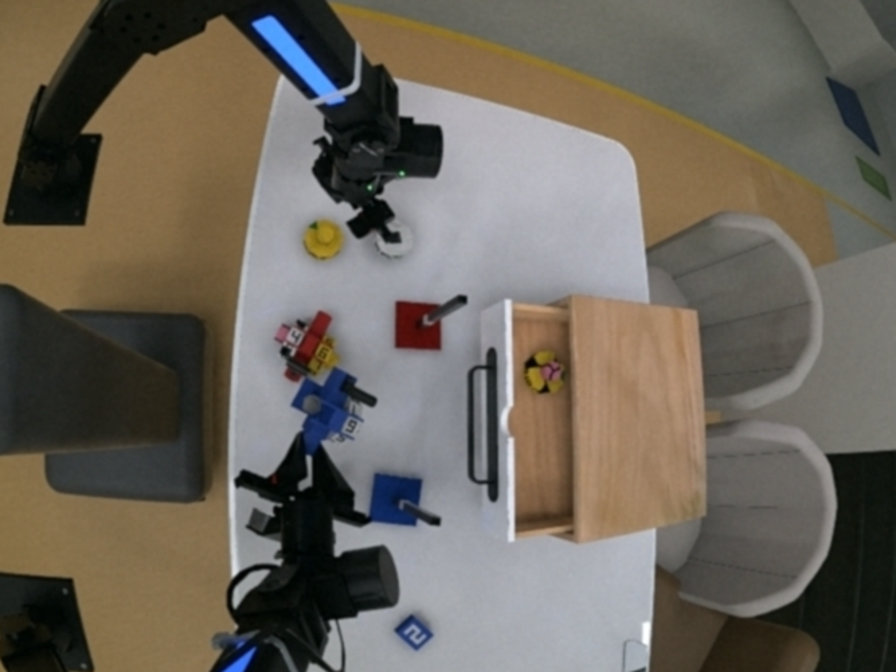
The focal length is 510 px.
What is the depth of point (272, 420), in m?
0.69
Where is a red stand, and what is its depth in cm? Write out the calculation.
Location: (419, 316)
Endpoints: (431, 303), (431, 350)
Size in pixels = 350 − 303 = 47 px
Physical size ≈ 7.7 cm
Distance = focal length × physical size / size in pixels = 510 × 7.7 / 47 = 83.6 cm
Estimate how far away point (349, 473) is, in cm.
71.9
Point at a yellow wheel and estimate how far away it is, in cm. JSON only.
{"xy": [321, 243], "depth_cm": 74.4}
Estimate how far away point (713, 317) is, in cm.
141.0
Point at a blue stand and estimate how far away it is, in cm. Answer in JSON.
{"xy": [390, 489], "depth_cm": 73.2}
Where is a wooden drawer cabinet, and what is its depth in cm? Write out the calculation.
Location: (548, 467)
Endpoints: (587, 295), (587, 542)
Size in pixels = 542 − 295 = 247 px
Physical size ≈ 34.5 cm
Distance = focal length × physical size / size in pixels = 510 × 34.5 / 247 = 71.2 cm
